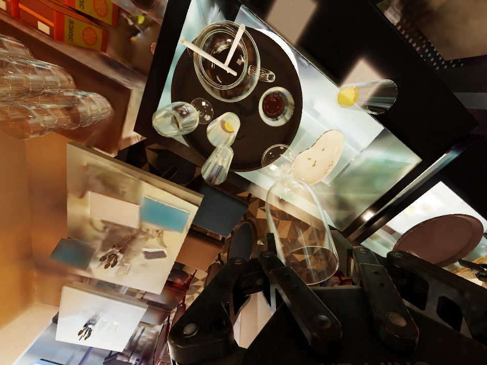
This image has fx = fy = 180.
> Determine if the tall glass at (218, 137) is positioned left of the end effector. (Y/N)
Y
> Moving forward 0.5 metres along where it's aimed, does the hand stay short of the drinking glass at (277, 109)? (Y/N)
N
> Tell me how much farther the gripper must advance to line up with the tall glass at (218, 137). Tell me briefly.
0.305 metres.
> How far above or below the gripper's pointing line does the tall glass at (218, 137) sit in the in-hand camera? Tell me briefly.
Around 0.130 metres up, I think.
